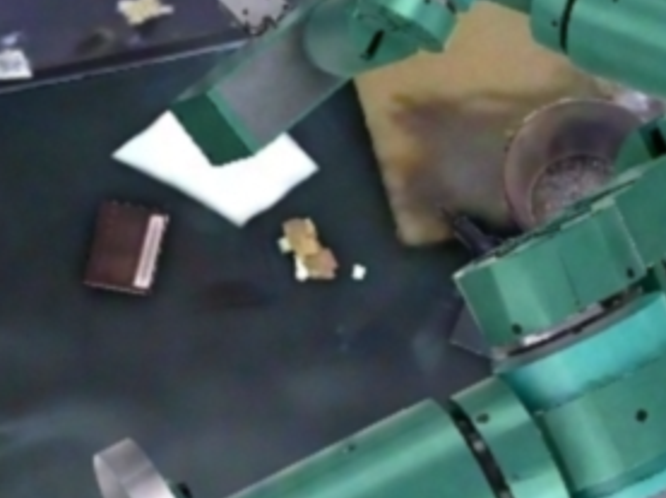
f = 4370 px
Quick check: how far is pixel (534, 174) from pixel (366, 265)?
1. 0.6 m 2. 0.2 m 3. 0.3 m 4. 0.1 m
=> 4.
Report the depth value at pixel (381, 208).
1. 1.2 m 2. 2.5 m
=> 2.
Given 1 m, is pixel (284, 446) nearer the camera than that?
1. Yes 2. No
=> 2.
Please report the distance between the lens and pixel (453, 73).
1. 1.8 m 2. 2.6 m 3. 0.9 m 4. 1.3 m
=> 2.
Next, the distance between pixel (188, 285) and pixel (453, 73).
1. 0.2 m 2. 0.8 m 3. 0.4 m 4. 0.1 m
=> 1.
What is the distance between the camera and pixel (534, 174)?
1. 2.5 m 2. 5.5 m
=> 1.
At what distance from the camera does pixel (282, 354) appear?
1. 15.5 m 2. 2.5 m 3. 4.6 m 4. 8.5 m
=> 2.
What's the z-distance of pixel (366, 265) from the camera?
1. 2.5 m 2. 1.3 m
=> 1.
